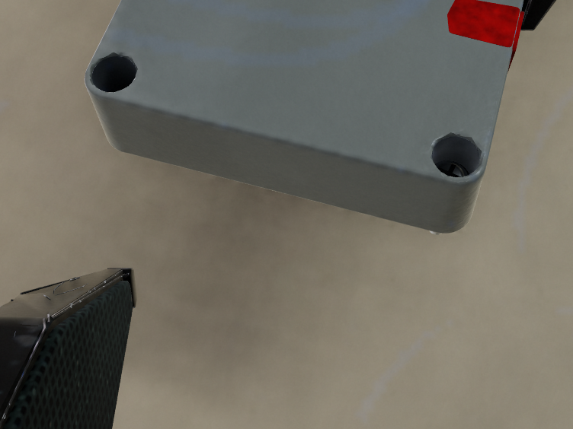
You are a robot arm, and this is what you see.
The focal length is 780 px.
Prompt: How far into the scene is the surface at (271,128), counting from the camera?
Options: 13.6 cm | 7.3 cm
Response: 13.6 cm

Prompt: Estimate depth: the surface at (186,306).
Options: 20.6 cm | 29.9 cm
Response: 20.6 cm

Prompt: depth of the surface at (157,362)
Options: 13.1 cm | 20.0 cm
Response: 20.0 cm

